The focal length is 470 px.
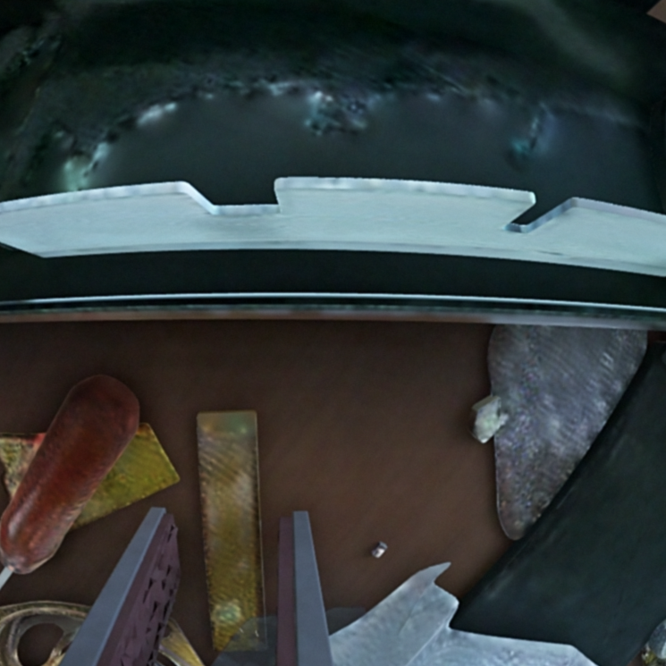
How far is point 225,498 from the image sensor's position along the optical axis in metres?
0.106

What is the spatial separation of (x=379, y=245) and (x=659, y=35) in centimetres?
8.8

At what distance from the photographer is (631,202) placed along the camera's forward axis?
10.1cm

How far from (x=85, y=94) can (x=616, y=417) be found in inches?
6.25

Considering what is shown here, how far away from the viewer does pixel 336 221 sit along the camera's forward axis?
2.58 inches

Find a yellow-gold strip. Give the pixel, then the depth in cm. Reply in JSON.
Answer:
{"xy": [232, 551], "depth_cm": 10.7}

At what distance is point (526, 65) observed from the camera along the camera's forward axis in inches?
3.87

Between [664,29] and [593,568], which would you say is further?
[593,568]

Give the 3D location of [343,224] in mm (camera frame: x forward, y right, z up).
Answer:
(68, 2, 16)

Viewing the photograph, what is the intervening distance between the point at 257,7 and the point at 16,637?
0.186 meters

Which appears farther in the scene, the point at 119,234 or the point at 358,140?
the point at 358,140

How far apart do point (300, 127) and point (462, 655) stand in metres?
0.132

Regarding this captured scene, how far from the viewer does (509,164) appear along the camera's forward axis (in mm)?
97

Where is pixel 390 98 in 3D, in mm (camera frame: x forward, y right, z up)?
(94, 14, 52)

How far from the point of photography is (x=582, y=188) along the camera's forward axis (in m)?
0.099

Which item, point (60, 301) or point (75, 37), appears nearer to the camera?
point (60, 301)

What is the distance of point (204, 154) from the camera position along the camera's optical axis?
0.292 feet

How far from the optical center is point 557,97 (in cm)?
9.9
